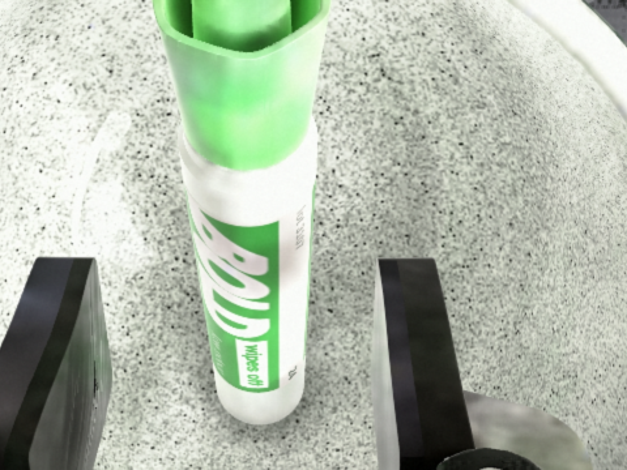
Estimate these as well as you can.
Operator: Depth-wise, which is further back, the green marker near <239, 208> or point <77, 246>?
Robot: point <77, 246>
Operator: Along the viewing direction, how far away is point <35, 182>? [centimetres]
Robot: 18.9 cm
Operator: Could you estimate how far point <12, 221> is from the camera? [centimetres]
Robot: 18.7 cm
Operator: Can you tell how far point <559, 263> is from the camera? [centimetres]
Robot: 17.3 cm
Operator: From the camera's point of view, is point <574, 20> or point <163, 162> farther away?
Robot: point <163, 162>
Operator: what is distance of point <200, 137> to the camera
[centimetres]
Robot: 11.4 cm
